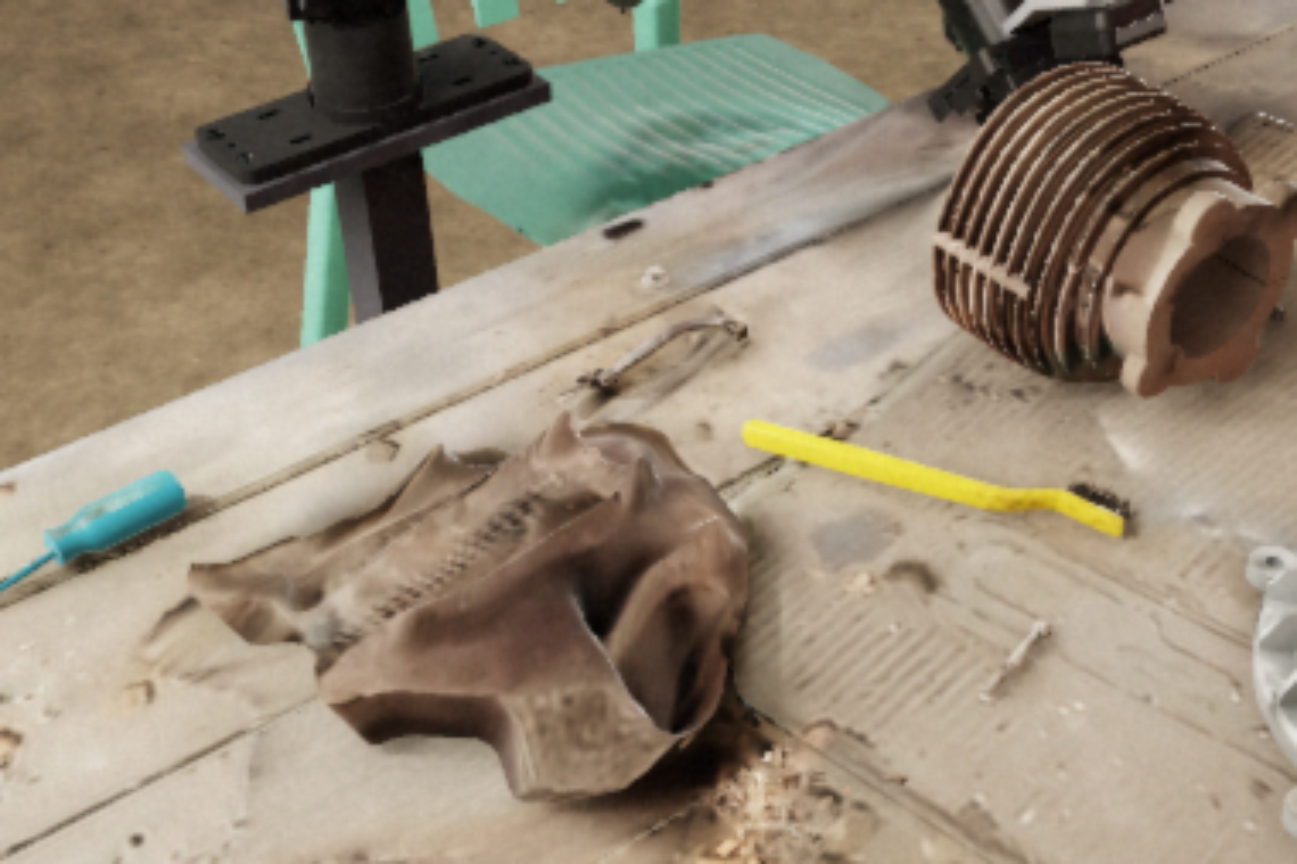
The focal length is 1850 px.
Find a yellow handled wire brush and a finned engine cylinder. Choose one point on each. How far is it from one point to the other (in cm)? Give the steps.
Yellow handled wire brush: pixel (1110, 520), depth ≈ 76.9 cm
Finned engine cylinder: pixel (1066, 216), depth ≈ 79.9 cm
Offset across the image ≈ 13.1 cm
Depth offset = 79.9 − 76.9 = 3.0 cm
Distance = √(offset across the image² + depth offset²) = √(13.1² + 3.0²) = 13.4 cm
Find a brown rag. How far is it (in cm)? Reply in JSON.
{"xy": [445, 612], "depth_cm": 71.5}
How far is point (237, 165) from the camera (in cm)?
104.3
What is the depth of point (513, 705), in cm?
67.7
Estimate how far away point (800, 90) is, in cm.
149.5
